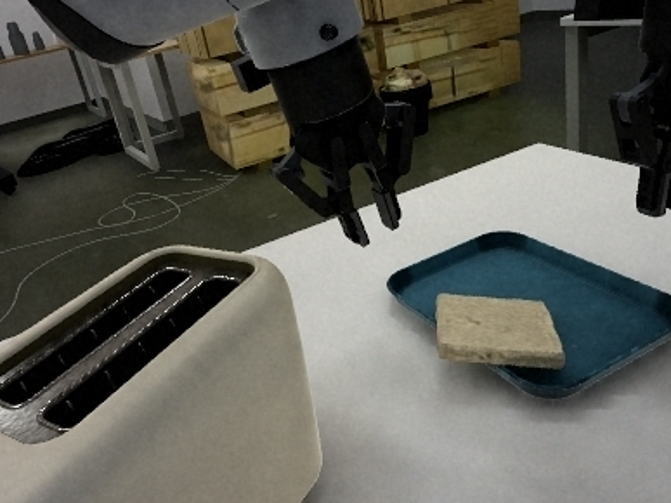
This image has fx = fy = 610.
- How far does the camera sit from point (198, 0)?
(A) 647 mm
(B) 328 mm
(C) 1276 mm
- B
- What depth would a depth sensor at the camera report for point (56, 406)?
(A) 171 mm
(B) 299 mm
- B
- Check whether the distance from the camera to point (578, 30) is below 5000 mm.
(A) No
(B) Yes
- B
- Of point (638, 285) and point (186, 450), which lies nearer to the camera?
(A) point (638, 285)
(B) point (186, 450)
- B
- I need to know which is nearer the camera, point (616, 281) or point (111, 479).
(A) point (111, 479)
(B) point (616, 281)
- A
